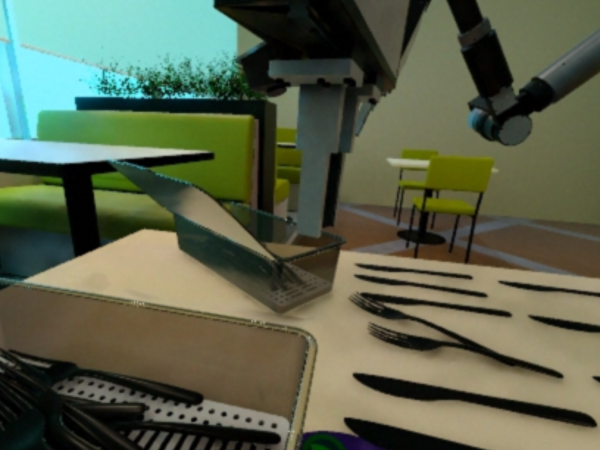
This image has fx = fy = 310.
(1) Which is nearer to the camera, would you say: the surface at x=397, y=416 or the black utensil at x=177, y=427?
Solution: the black utensil at x=177, y=427
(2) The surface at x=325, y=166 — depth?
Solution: approx. 16.1 cm
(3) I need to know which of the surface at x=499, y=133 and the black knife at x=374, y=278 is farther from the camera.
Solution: the surface at x=499, y=133
